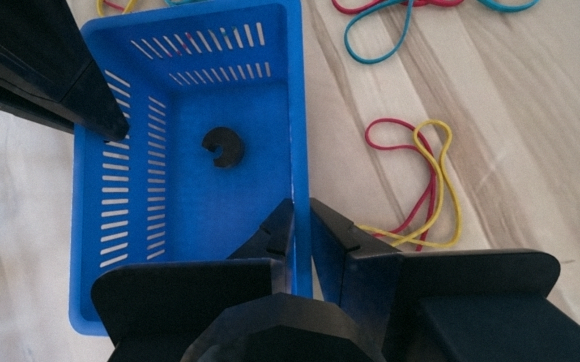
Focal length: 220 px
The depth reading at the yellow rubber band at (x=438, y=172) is 0.145 meters.
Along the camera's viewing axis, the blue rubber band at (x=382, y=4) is 0.160 meters out.
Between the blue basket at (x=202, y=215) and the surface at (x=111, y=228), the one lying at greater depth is the blue basket at (x=202, y=215).
